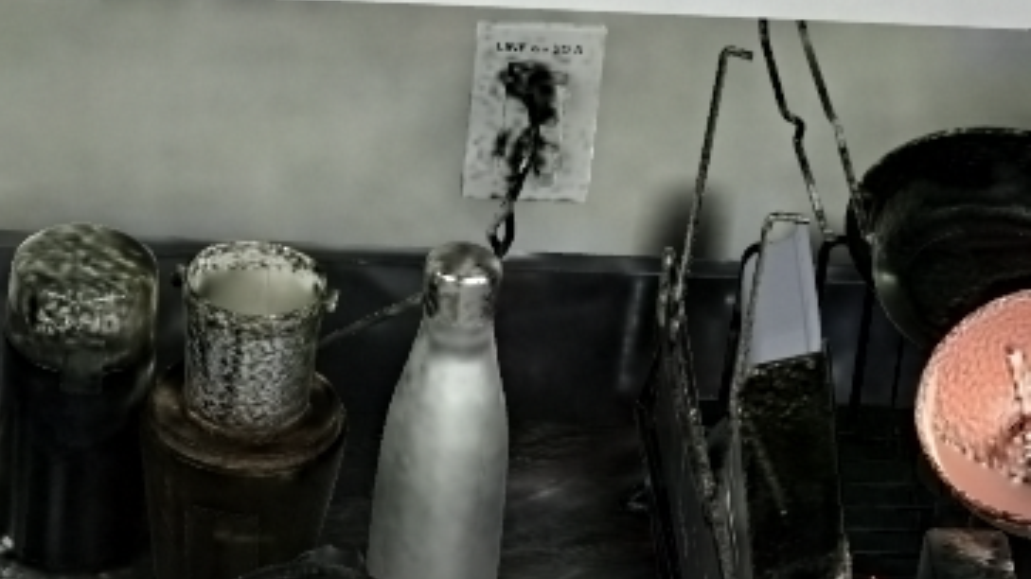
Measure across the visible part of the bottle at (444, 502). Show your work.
Actual span ≈ 6.8 cm
Endpoints: (375, 495), (502, 508)
Apparent span = sqrt((502 - 375)^2 + (508 - 495)^2) = 128 px
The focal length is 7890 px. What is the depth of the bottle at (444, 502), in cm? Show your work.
Depth = focal length * actual span / apparent span = 7890 * 6.8 / 128 = 419.2 cm
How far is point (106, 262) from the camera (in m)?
4.293
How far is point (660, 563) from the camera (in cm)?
431.4
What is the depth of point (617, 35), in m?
4.386
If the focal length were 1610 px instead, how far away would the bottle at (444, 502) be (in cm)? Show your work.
Depth = focal length * actual span / apparent span = 1610 * 6.8 / 128 = 85.5 cm
